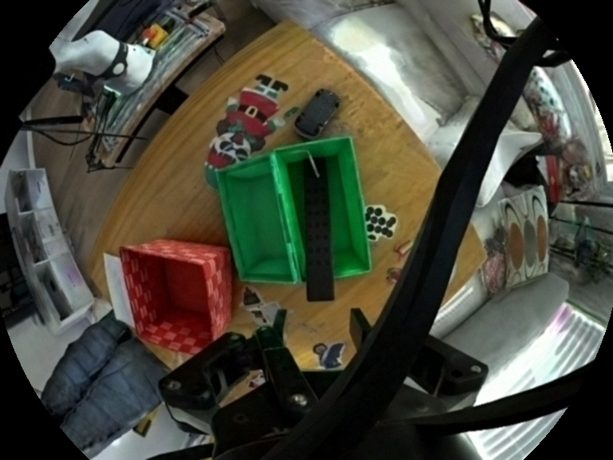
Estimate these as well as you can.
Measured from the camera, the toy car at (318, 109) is 0.227 m away.
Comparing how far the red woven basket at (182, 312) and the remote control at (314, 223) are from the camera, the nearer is the remote control.
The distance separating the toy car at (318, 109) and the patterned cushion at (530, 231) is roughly 1.087 m.
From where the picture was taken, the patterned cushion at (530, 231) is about 0.614 m away.
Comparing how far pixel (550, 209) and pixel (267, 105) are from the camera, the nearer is pixel (267, 105).
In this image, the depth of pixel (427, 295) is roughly 0.017 m.
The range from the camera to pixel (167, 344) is 0.214 m.
